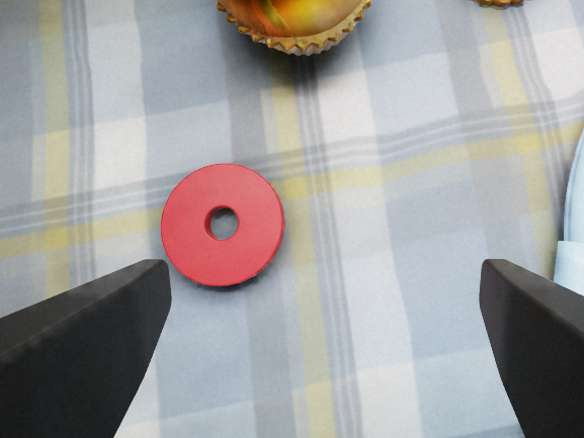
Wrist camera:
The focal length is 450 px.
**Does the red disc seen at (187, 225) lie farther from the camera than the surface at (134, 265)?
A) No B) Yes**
B

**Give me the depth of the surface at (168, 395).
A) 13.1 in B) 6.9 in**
B

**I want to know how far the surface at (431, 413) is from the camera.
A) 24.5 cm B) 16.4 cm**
B

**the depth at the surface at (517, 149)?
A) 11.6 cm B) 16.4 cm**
B

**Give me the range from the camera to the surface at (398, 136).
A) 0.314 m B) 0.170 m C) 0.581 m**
B

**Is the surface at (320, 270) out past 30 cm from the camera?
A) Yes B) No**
B

